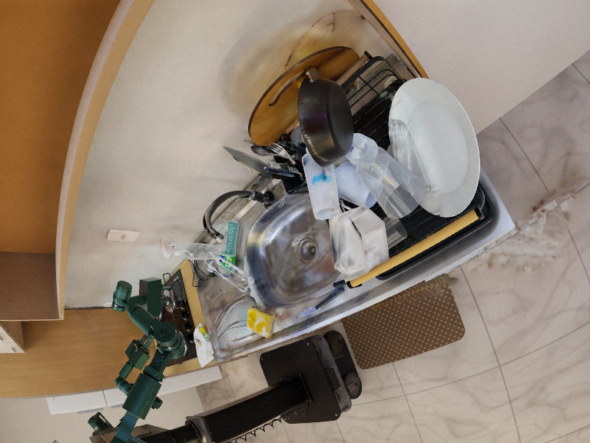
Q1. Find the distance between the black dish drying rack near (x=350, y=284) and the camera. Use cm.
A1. 53.3 centimeters

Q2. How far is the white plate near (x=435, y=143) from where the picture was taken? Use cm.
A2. 47.6 centimeters

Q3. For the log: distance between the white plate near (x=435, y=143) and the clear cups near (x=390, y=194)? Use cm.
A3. 13.1 centimeters

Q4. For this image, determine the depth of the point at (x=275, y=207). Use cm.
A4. 94.3 centimeters

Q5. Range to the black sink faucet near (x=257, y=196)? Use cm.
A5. 88.6 centimeters

